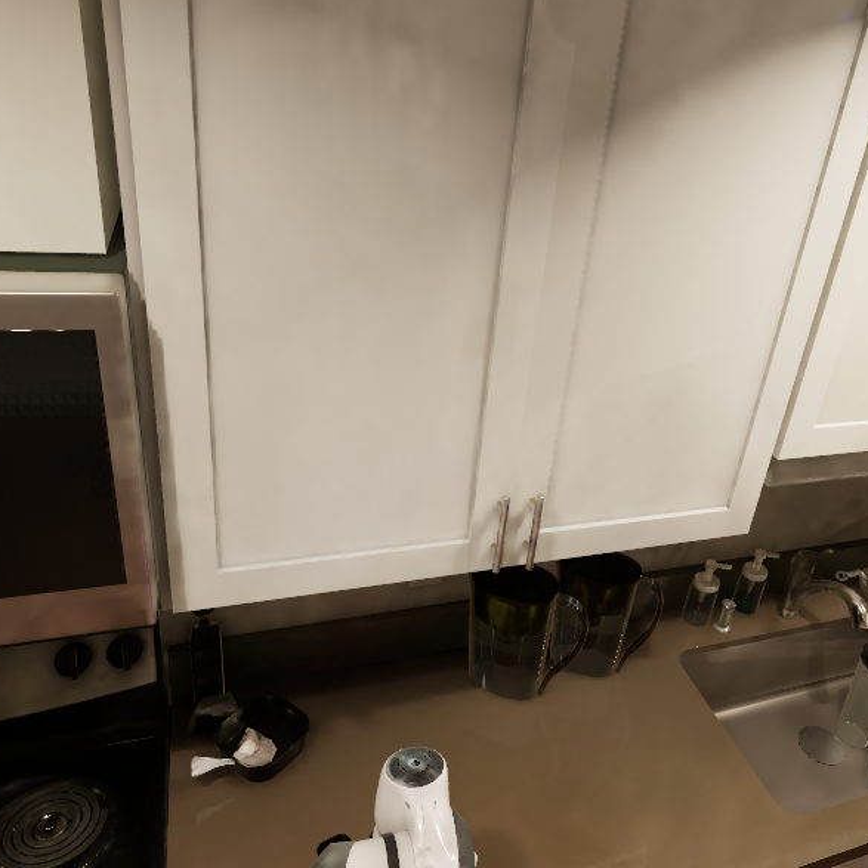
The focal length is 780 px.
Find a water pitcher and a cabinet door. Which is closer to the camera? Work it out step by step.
Water pitcher: at (512, 638), depth ≈ 146.4 cm
Cabinet door: at (286, 318), depth ≈ 90.1 cm
Compare the depths: 90.1 < 146.4
Answer: cabinet door
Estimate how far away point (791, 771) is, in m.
1.743
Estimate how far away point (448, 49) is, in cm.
83.4
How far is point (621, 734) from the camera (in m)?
1.496
